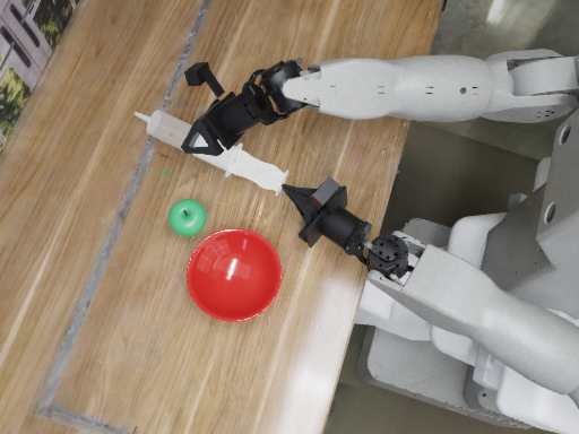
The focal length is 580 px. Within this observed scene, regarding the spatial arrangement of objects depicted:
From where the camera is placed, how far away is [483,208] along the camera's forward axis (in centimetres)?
203.6

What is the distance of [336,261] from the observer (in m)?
1.062

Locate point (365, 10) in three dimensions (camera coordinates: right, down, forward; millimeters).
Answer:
(163, -441, 1232)

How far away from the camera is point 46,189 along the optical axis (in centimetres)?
108.6

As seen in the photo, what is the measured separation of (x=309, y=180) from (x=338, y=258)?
16.2cm

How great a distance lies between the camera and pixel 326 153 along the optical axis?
1.128m

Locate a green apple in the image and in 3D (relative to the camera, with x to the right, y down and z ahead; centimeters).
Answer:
(188, 218), at (-17.7, 0.3, 101.0)

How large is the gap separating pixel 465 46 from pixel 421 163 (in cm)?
50.2

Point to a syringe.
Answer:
(243, 164)

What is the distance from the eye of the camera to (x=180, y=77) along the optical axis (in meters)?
1.168

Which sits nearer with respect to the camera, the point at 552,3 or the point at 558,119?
the point at 552,3

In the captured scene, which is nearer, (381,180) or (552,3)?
(381,180)

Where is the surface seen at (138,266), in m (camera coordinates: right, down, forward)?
(-0.274, 0.089, 1.047)

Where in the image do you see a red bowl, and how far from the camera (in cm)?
(221,288), 102.8 cm

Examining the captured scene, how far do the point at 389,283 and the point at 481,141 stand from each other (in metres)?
1.391

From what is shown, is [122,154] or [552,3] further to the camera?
[552,3]

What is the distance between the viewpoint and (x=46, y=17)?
1.142 metres

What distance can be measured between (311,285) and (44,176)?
1.785 ft

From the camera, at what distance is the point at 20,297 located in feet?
3.355

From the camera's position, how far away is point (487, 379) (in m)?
1.030
